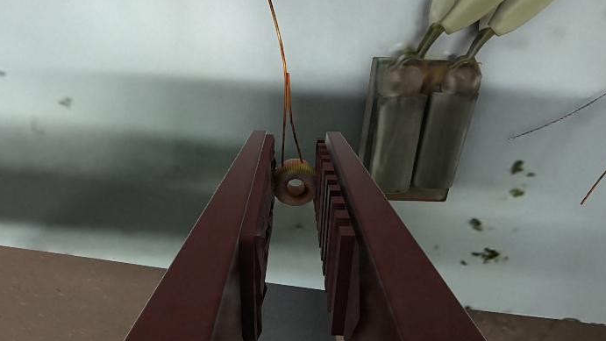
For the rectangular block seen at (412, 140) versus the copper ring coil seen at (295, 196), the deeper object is the rectangular block.
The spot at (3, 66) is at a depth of 10.9 cm.
